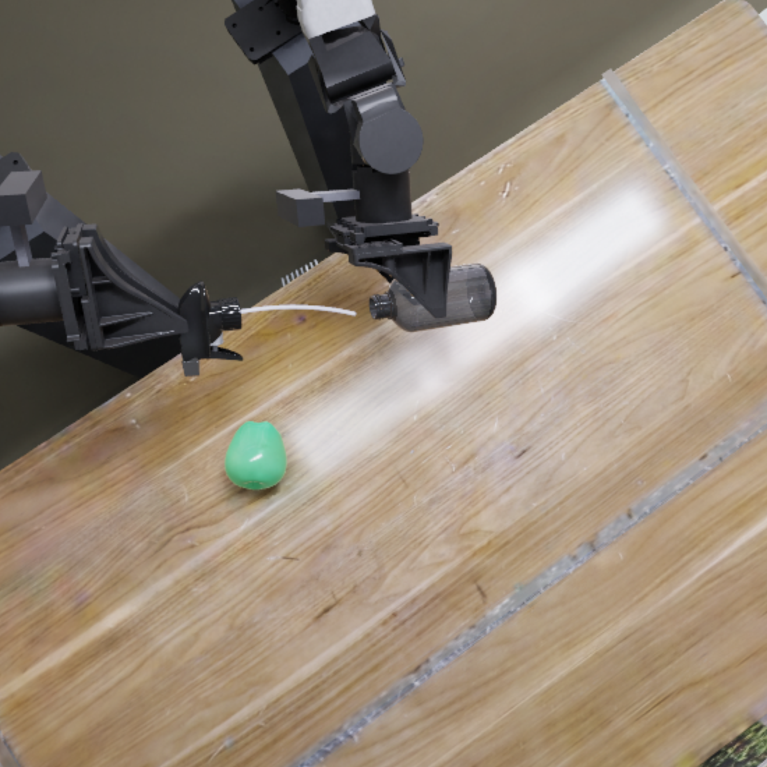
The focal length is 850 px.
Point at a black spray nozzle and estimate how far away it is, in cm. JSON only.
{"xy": [195, 345], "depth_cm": 82.0}
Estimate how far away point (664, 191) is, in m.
1.072
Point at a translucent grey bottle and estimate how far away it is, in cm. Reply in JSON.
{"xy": [407, 313], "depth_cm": 87.3}
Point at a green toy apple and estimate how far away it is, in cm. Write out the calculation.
Location: (257, 465)
Opposite edges: (255, 422), (255, 489)
Apparent size = 489 - 422 = 67 px
Physical size: about 7.6 cm
Distance from the camera = focal length * physical size / apparent size = 850 * 7.6 / 67 = 96.4 cm
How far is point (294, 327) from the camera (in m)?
1.038
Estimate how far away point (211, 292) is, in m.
1.932
